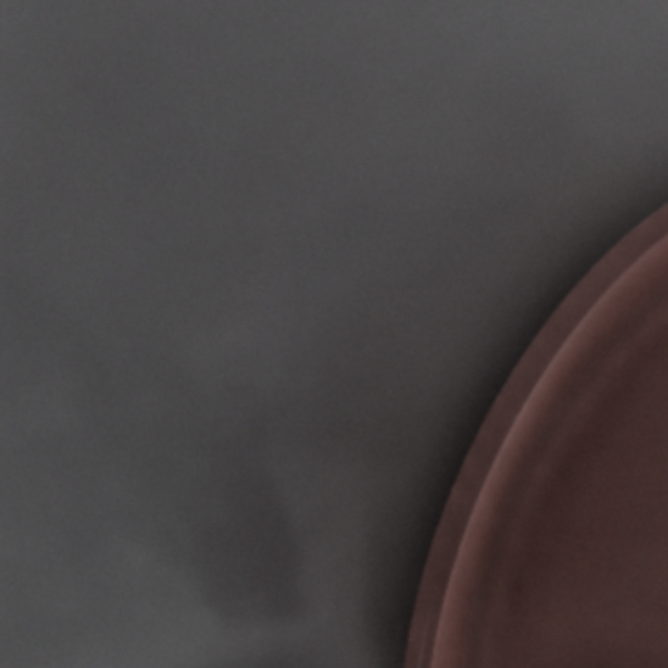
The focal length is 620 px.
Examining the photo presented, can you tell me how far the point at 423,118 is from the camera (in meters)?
0.110

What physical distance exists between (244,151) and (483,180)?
0.142 ft

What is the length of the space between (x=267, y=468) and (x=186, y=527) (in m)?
0.018

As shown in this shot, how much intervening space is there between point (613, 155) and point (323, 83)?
57 mm

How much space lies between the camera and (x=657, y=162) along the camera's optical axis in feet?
0.363

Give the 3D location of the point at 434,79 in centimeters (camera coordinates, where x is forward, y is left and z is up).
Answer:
(11.1, -1.7, 4.9)

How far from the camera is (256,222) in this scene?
0.352ft

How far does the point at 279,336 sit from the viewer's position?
0.346 feet

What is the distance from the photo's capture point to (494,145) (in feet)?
0.360

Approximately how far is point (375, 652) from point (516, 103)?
4.19 inches

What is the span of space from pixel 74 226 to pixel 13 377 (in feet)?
0.095

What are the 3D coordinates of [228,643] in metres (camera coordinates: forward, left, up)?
(0.101, 0.021, -0.054)

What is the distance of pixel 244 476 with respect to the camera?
103 mm

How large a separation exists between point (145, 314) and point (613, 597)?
0.325 feet

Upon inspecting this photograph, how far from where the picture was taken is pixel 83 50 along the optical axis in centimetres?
11.0

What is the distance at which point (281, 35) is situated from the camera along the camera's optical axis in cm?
11.1

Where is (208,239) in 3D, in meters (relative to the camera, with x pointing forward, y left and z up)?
(0.107, 0.022, 0.017)

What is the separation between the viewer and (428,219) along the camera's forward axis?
10.8cm
